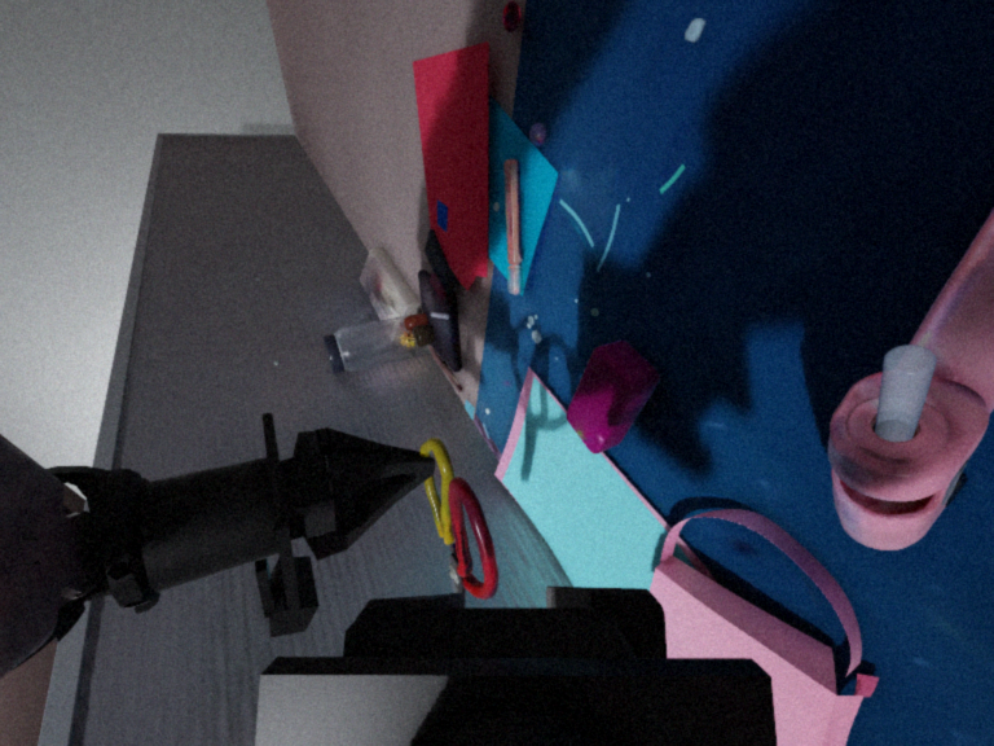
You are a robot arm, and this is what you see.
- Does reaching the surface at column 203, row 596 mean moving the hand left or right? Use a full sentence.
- From the hand's current position, the surface at column 203, row 596 is to the left.
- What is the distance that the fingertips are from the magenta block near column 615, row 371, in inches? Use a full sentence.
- From the end effector fingertips to the magenta block near column 615, row 371 it is 6 in.
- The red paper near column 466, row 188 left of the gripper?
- Yes
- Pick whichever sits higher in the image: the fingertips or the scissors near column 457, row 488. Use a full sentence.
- The scissors near column 457, row 488 is higher in the image.
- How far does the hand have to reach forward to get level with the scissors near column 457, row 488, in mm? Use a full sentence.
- Looking down the gripper's axis, the fingertips are behind the scissors near column 457, row 488 by 29 mm.
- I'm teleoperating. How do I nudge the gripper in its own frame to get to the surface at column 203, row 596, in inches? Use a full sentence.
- Measured from the fingertips in the end effector's frame, the surface at column 203, row 596 lies 13 in to the left, 4 in down and 10 in forward.
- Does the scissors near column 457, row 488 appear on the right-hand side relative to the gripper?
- No
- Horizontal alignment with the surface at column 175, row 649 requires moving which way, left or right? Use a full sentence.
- For alignment with the surface at column 175, row 649, the direction of travel is left.
